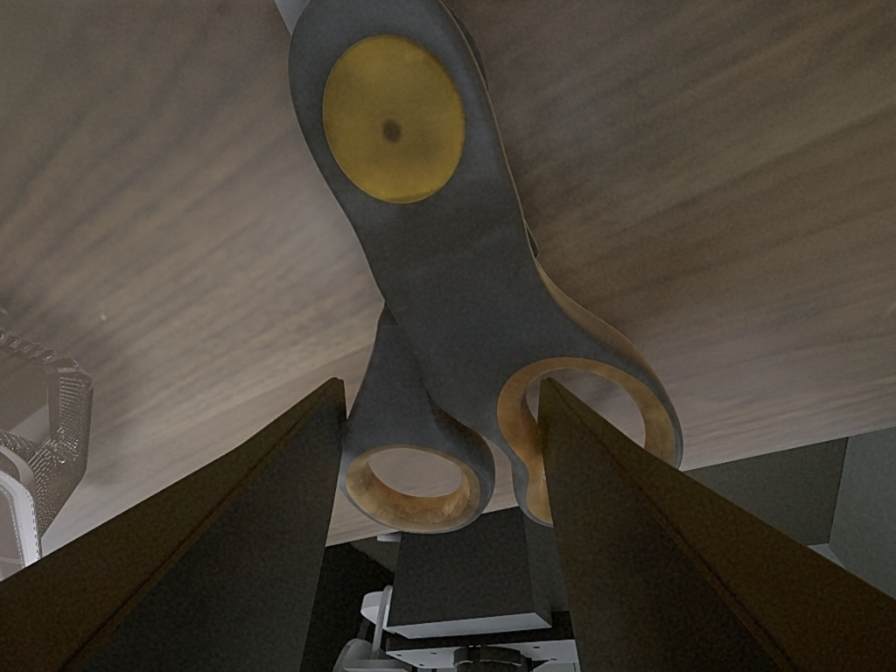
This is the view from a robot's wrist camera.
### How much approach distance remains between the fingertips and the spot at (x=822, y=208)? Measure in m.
0.008 metres.

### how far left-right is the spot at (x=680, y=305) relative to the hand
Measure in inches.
Right 2.5 inches.

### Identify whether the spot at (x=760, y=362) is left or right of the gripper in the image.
Right.

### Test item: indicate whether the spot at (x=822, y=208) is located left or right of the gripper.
Right.

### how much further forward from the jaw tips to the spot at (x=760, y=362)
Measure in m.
0.023 metres.

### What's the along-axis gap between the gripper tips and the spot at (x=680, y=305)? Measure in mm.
19 millimetres.

